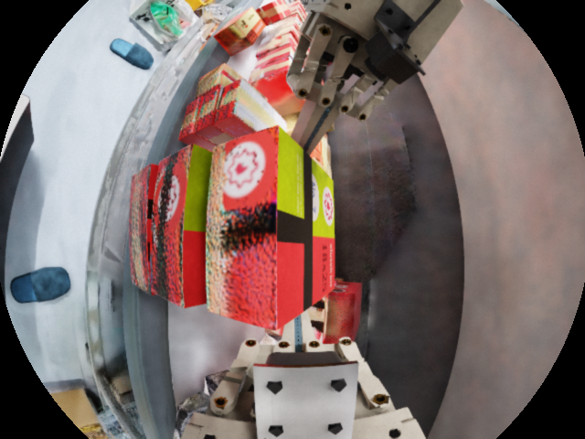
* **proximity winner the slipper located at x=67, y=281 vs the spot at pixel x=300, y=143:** the spot at pixel x=300, y=143
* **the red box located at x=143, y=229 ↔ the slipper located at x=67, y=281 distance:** 25.4 inches
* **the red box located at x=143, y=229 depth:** 5.8 inches
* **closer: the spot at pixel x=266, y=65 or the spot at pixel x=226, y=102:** the spot at pixel x=226, y=102
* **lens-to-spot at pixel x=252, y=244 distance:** 4.4 inches
